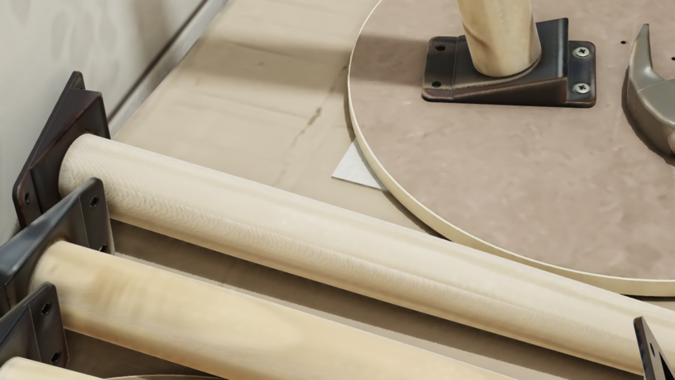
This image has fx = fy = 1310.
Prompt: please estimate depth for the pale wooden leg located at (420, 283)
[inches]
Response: Estimated at 21.3 inches.

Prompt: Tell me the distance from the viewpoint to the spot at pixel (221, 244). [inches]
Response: The spot at pixel (221, 244) sits about 22.5 inches away.

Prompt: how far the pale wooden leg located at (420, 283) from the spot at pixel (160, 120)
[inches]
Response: Just about 7.6 inches.

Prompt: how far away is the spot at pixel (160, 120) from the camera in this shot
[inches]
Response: Maybe 26.3 inches.

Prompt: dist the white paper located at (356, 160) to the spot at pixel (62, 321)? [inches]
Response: It comes to 6.8 inches.

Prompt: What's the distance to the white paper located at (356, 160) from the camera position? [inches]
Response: Close to 25.0 inches.

